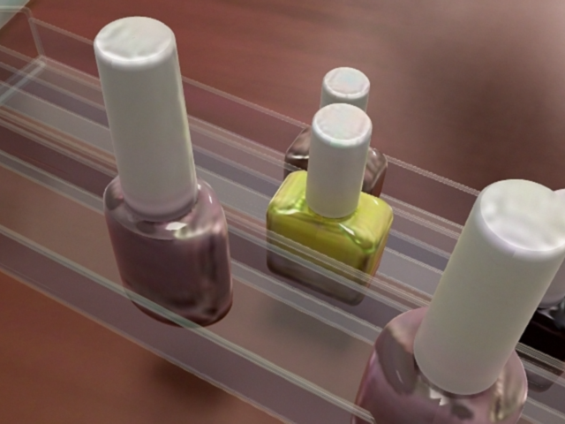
1. Need to know how much deeper the point at x=523, y=157 is than the point at x=376, y=206.
Approximately 11.3 cm.
2. Which is more close to camera, the point at x=412, y=359 or the point at x=447, y=122?
The point at x=412, y=359.
3. how much deeper in the frame is the point at x=274, y=11 than the point at x=309, y=192
Approximately 19.2 cm.
4. Could you estimate how far the point at x=342, y=135 is from the camera?
Approximately 16.7 cm.
5. how far away is the point at x=274, y=11 from the point at x=447, y=122
Approximately 12.5 cm.
